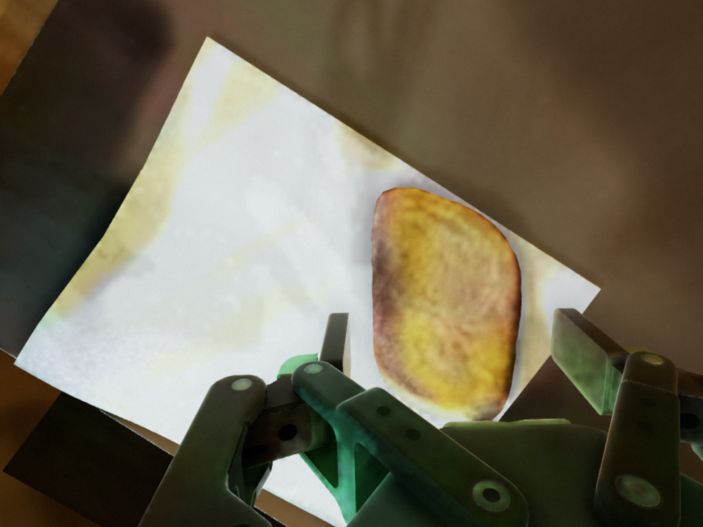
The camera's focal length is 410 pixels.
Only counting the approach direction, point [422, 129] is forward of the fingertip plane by 0.8 centimeters.
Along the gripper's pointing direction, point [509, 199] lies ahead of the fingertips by 0.7 centimeters.
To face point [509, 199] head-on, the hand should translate 2.5 centimeters right and 5.0 centimeters up.
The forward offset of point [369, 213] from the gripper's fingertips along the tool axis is 0.6 centimeters.
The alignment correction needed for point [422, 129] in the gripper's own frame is 1.1 centimeters left and 7.7 centimeters up.
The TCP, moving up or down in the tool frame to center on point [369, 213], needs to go 4.5 centimeters up.
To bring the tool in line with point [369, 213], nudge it left.
